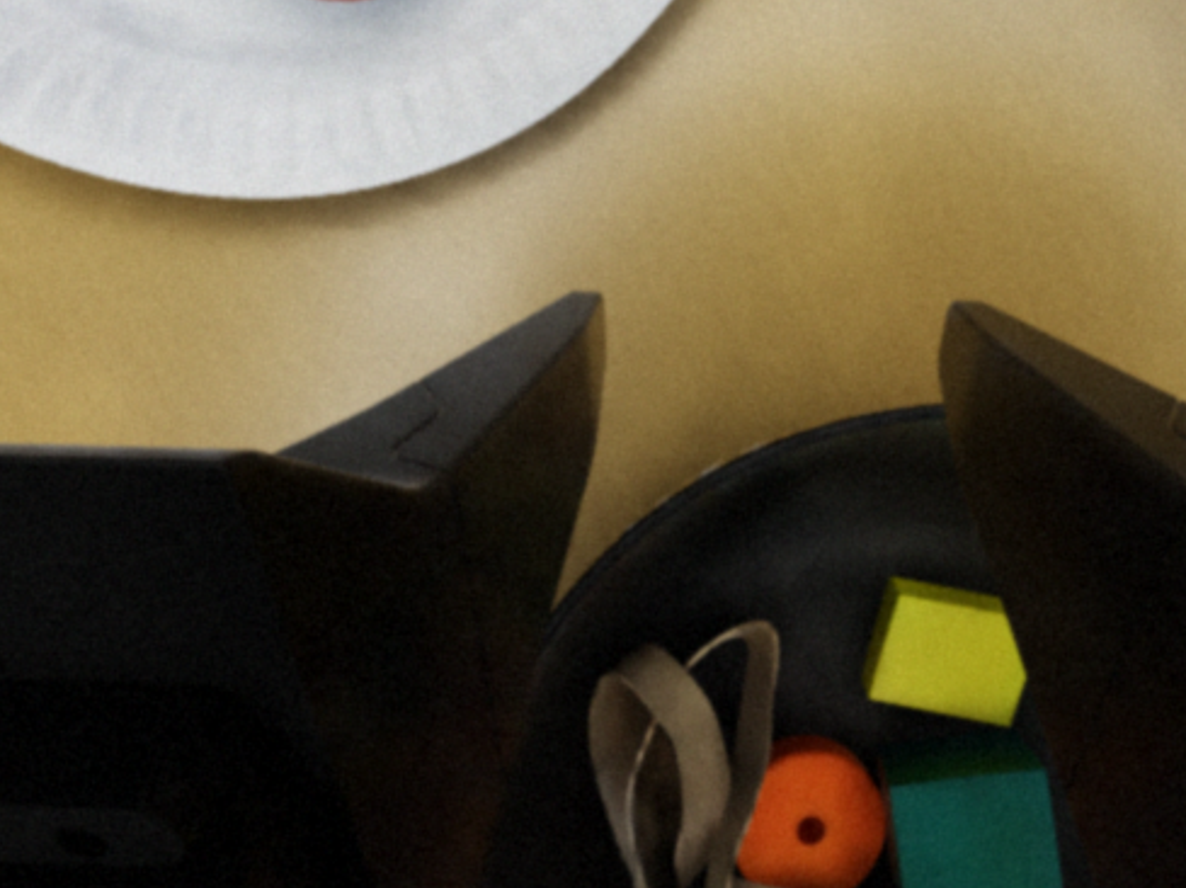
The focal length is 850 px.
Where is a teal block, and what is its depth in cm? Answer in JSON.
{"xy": [1005, 855], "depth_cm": 18.0}
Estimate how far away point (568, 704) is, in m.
0.172
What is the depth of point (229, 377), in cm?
19.4
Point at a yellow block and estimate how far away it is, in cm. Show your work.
Location: (964, 651)
Edges: (936, 713), (961, 590)
Span in pixels = sqrt((961 - 936)^2 + (713 - 590)^2) = 126 px
Real span: about 2.8 cm
Distance = focal length * real span / span in pixels = 850 * 2.8 / 126 = 18.9 cm
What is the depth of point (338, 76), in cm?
18.2
